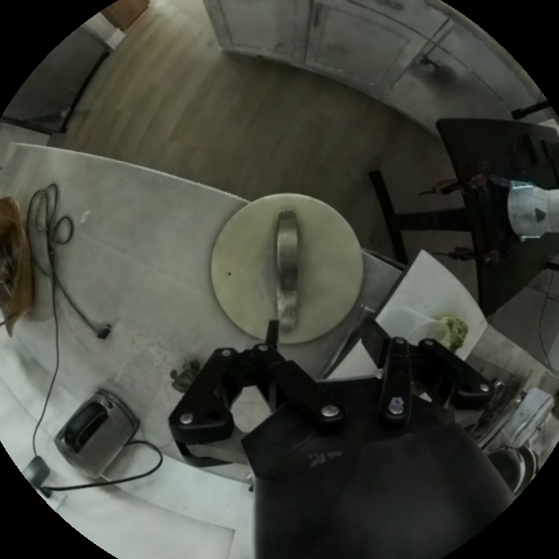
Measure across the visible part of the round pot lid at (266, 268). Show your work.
True size ≈ 20.0 cm
Endpoints: (211, 268), (363, 268)
Size in pixels = 363 − 211 = 152 px
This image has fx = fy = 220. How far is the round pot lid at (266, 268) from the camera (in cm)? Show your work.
Depth = focal length × true size ÷ size in pixels = 220 × 20.0 ÷ 152 = 28.9 cm
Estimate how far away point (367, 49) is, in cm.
56.9
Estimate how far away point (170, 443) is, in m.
0.383
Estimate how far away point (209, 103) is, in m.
1.033
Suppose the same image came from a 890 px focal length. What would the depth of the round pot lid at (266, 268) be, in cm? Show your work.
Depth = focal length × true size ÷ size in pixels = 890 × 20.0 ÷ 152 = 117.1 cm
